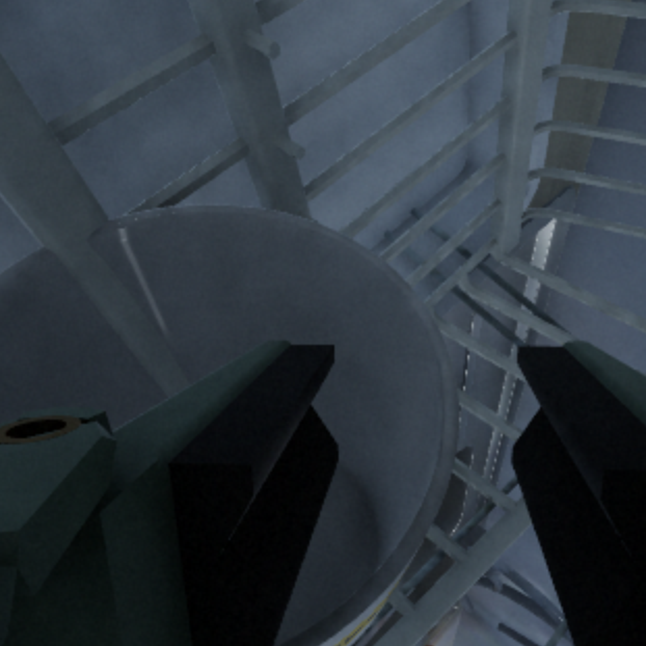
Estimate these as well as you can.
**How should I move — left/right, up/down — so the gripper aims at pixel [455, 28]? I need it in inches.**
right by 0.4 inches, then up by 4.1 inches

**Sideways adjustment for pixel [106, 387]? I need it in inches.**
left by 2.8 inches

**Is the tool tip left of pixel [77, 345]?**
no

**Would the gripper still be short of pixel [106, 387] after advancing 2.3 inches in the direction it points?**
no

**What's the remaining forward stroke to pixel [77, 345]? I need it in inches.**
0.6 inches

